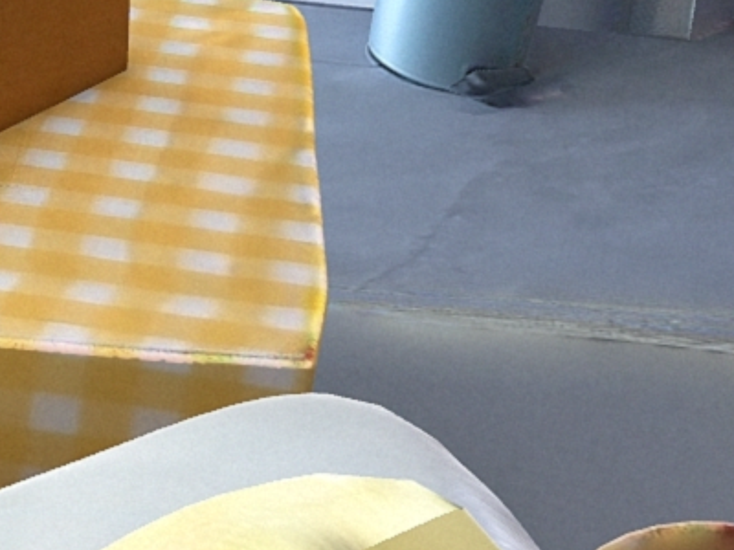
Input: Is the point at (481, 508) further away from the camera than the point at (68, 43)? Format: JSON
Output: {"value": false}
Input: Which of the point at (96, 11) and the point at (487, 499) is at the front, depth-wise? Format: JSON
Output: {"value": "point at (487, 499)"}
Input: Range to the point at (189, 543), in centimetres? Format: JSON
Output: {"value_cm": 50}
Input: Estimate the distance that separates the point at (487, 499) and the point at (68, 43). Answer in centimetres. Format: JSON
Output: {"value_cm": 69}
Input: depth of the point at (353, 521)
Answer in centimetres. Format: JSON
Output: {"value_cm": 51}
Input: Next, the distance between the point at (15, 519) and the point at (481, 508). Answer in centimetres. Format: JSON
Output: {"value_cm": 18}
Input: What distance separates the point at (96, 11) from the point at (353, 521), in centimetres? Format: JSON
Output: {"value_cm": 86}
